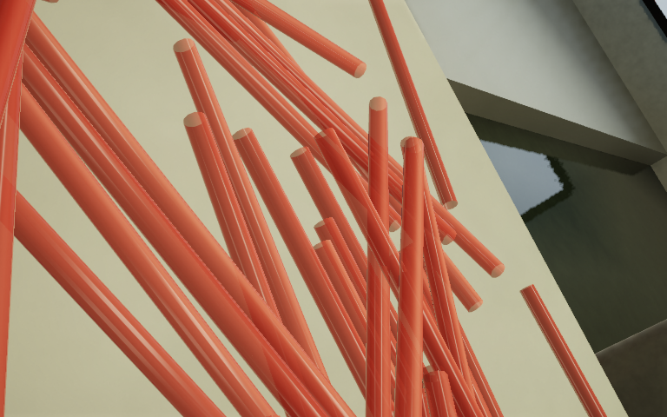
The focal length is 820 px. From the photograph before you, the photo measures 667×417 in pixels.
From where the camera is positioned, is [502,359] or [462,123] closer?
[502,359]

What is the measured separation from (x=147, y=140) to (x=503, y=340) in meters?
0.135

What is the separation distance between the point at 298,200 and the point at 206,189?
1.30 inches

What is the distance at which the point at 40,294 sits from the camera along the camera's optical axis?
137 millimetres

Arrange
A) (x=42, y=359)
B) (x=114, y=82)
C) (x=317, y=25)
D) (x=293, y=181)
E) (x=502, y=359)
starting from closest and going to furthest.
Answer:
(x=42, y=359) → (x=114, y=82) → (x=293, y=181) → (x=502, y=359) → (x=317, y=25)

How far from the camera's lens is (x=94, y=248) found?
0.497 feet

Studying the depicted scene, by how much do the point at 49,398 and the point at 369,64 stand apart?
19.4cm

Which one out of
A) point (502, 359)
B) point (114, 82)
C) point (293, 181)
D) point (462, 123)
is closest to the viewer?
point (114, 82)

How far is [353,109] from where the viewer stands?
10.44 inches

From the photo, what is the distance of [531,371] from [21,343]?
0.175 m

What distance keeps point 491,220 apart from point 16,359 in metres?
0.207

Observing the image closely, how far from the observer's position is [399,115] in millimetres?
290

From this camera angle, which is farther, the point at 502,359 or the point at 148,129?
the point at 502,359

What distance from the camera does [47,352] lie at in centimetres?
13.2

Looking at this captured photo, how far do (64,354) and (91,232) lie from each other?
0.027 metres

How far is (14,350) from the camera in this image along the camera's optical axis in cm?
12.8

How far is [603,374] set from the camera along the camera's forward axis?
0.996 ft

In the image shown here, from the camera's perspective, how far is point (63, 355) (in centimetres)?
13.4

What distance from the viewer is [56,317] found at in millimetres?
137

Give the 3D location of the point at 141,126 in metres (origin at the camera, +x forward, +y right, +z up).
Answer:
(0.180, -0.042, 0.018)

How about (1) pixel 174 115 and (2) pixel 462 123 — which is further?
(2) pixel 462 123

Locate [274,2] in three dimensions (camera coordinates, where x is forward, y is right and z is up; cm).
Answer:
(26.3, -1.9, 6.6)

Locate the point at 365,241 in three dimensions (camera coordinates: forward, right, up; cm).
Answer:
(22.6, 0.9, -0.9)
